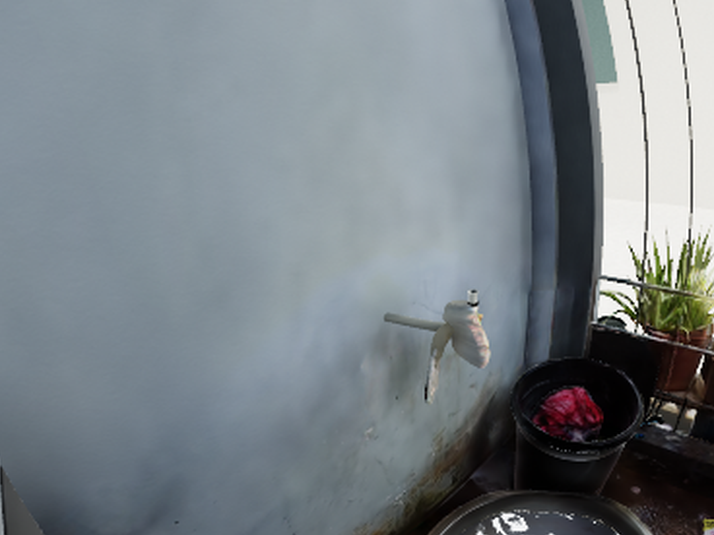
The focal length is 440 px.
the point at (668,353) depth from viewpoint: 0.979 metres.
deeper object, the point at (588,473) vs the point at (594,353): The point at (594,353).
closer to viewer the point at (546,450) vs the point at (637,340): The point at (546,450).
camera range to the point at (588,497): 0.846 metres.
the point at (687,380) distance from lens: 0.968 metres.
